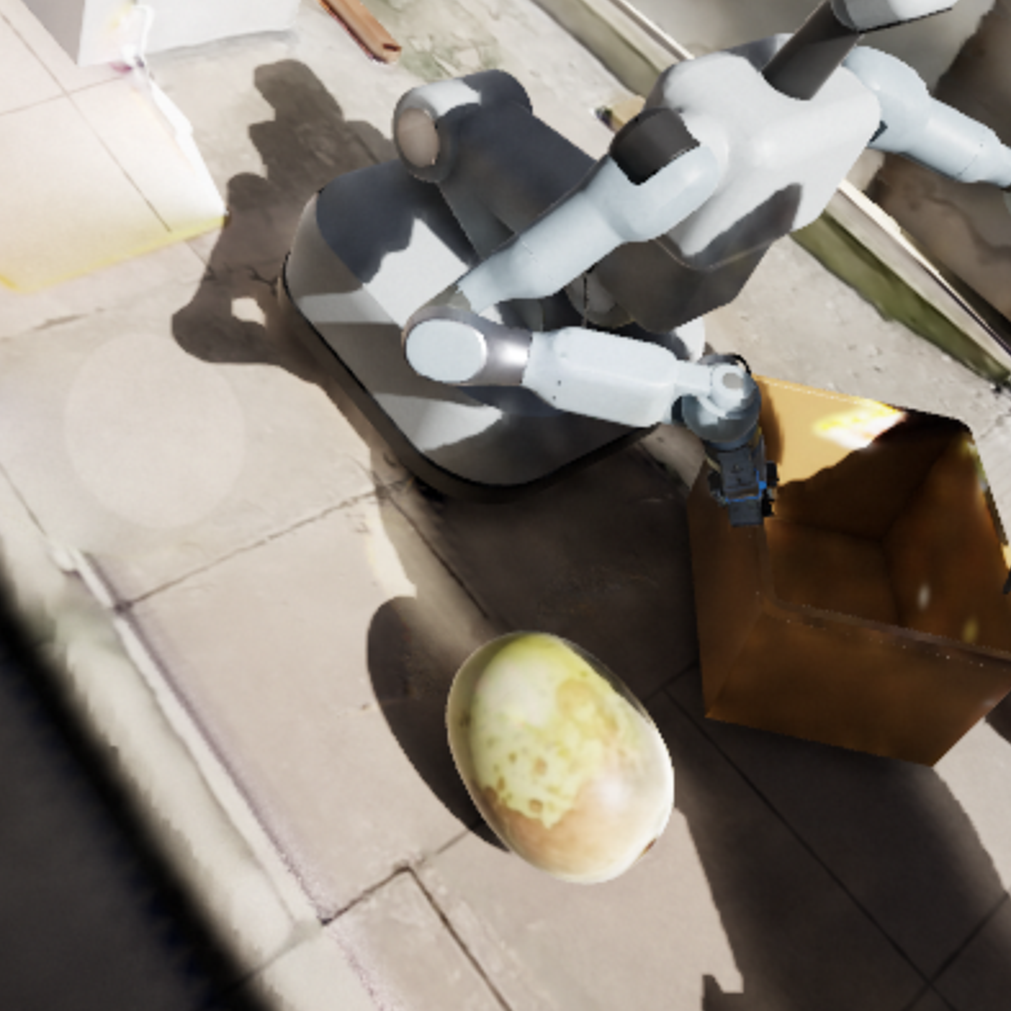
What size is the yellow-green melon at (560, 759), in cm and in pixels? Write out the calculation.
Real span ≈ 31.2 cm
Edge pixels: (464, 663), (650, 849)
Apparent span = sqrt((650 - 464)^2 + (849 - 663)^2) = 263 px
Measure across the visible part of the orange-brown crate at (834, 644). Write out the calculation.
Real span ≈ 54.2 cm
Edge pixels: (832, 745), (906, 407)
Apparent span = sqrt((906 - 832)^2 + (745 - 407)^2) = 346 px
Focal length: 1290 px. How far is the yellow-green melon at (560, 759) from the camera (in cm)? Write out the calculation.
Distance from the camera = focal length * real span / apparent span = 1290 * 31.2 / 263 = 153.0 cm
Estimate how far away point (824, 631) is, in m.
1.695
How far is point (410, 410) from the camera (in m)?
1.972
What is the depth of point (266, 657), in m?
1.783
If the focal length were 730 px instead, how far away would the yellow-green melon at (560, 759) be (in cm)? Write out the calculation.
Distance from the camera = focal length * real span / apparent span = 730 * 31.2 / 263 = 86.6 cm
